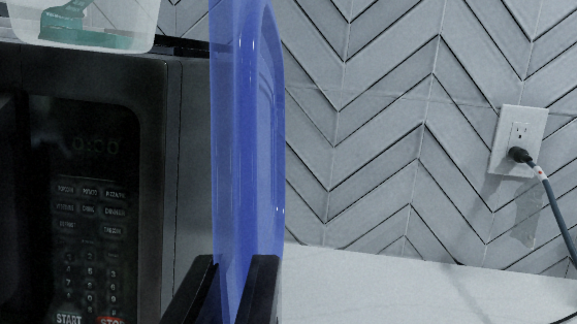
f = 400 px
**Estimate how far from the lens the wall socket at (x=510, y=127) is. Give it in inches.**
around 26.1 inches

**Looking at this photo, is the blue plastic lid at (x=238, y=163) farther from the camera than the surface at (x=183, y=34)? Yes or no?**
no

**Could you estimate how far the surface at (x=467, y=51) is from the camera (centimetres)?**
around 65.0 centimetres

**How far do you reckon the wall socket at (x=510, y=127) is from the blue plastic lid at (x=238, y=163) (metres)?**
around 0.698 metres

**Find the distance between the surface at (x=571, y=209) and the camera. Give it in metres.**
around 0.690 metres

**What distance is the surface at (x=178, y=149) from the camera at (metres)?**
around 0.324 metres

